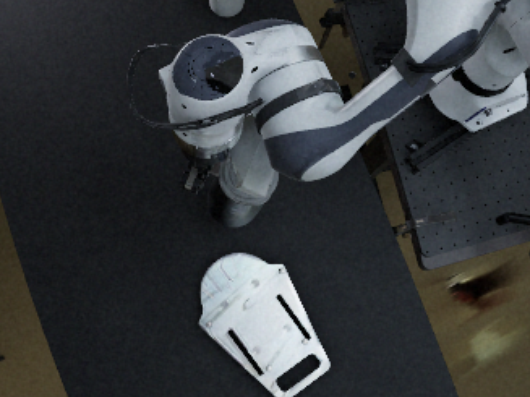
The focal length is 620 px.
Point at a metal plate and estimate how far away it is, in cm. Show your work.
Pixel: (243, 305)
Edges: (211, 265), (320, 375)
Size in pixels = √((320 − 211)² + (375 − 265)²) = 155 px
True size ≈ 28.0 cm
Distance = focal length × true size / size in pixels = 620 × 28.0 / 155 = 112.0 cm
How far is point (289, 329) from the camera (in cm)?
111.6
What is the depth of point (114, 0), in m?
1.19
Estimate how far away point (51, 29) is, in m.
1.17
